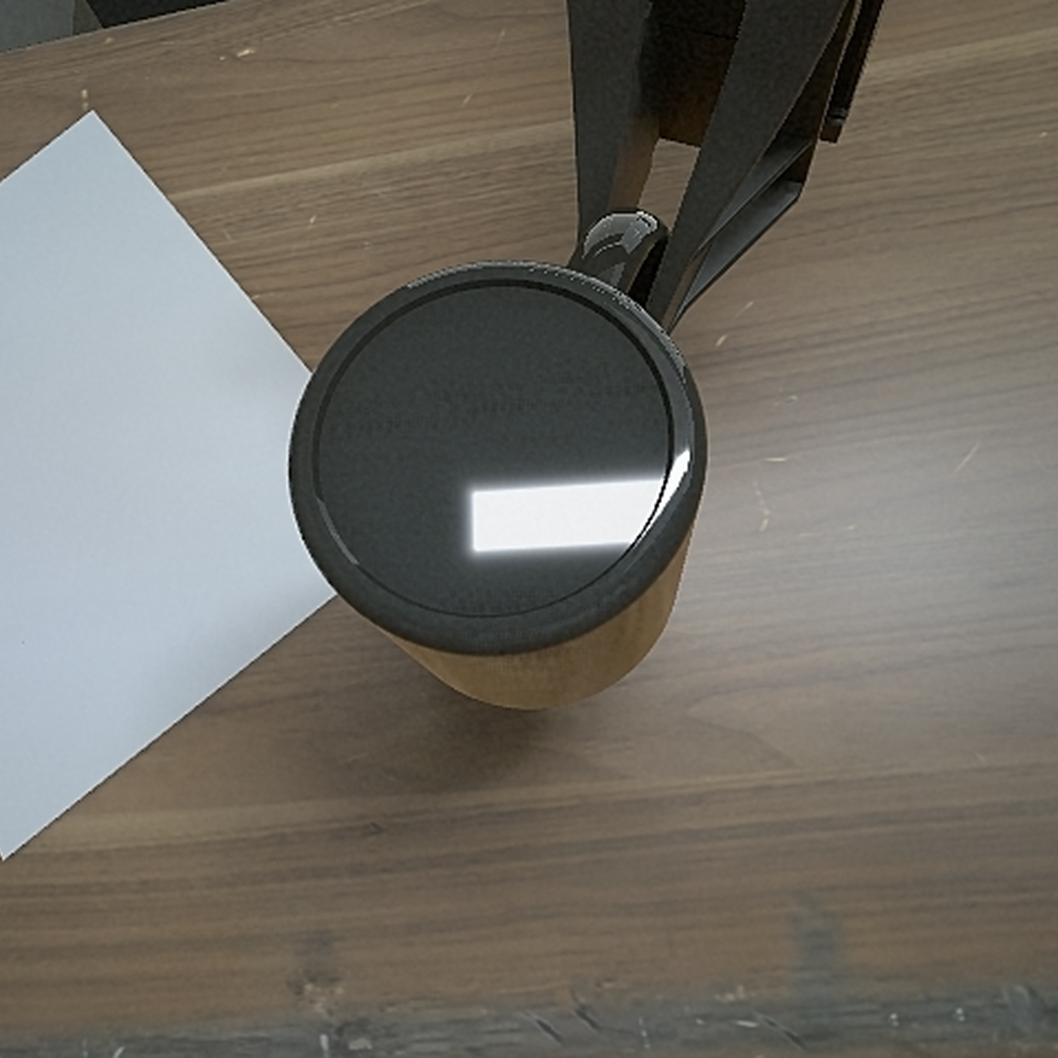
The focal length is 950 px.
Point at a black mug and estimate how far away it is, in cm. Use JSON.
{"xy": [477, 468], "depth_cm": 20.3}
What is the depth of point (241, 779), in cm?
36.7
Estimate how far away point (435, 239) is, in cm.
41.5
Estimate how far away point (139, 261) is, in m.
0.44
